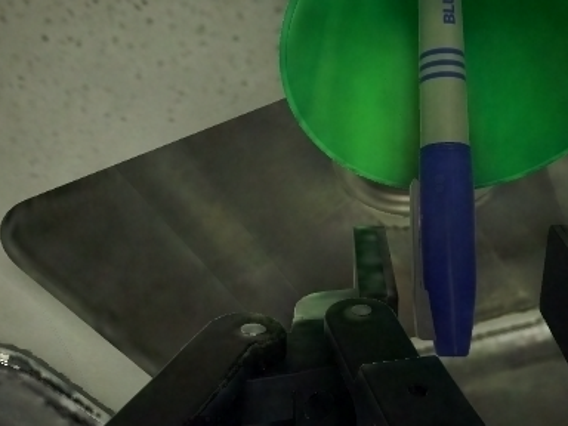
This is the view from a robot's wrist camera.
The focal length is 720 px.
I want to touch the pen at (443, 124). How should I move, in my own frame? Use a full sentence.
The fingertips will meet the pen at (443, 124) after a gripper-frame move of 0.2 in left, 1.2 in up and 0.6 in forward.

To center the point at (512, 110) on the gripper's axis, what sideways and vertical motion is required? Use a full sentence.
The in-plane displacement from the gripper axis to the point at (512, 110) amounts to 0.7 in right and 1.2 in up.

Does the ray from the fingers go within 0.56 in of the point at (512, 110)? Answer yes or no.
No

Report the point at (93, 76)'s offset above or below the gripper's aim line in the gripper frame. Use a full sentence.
The up/down offset of the point at (93, 76) from the tool axis, in the gripper frame, is 1.0 in up.

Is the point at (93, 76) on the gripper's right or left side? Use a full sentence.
The lateral correction needed for the point at (93, 76) is to the left.

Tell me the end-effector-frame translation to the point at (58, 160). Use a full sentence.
In the end effector's own frame, reaching the point at (58, 160) takes a move of 5.4 in left, 0.4 in down and 4.6 in forward.

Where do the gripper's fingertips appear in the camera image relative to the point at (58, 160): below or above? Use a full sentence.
In the camera image, the gripper's fingertips are below the point at (58, 160).

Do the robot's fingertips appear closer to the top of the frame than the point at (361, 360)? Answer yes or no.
Yes.

